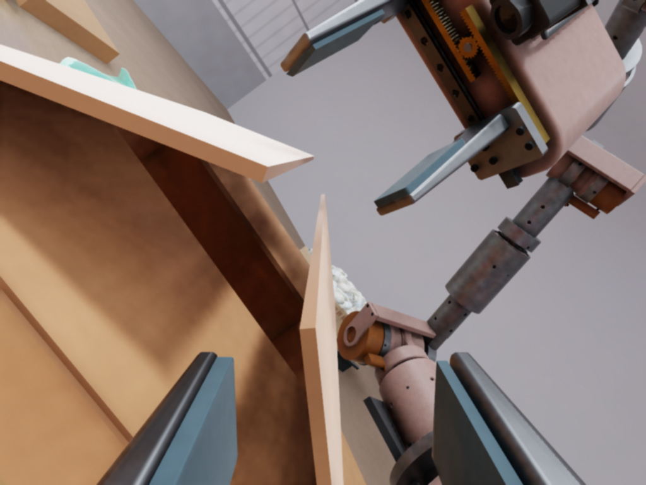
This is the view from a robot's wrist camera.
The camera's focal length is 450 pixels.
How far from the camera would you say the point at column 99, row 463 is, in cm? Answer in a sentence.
The distance between the lens and the point at column 99, row 463 is 9.3 cm.
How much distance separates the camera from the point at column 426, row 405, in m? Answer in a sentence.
In camera coordinates, the point at column 426, row 405 has a depth of 0.563 m.
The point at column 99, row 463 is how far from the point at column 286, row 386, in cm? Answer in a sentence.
The Euclidean distance from the point at column 286, row 386 to the point at column 99, row 463 measures 9.3 cm.
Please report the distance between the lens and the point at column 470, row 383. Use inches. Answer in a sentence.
Along the camera's viewing axis, the point at column 470, row 383 is 2.9 in out.
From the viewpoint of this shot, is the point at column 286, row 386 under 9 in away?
yes
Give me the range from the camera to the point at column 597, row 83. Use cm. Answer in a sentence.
In camera coordinates, the point at column 597, row 83 has a depth of 22.9 cm.
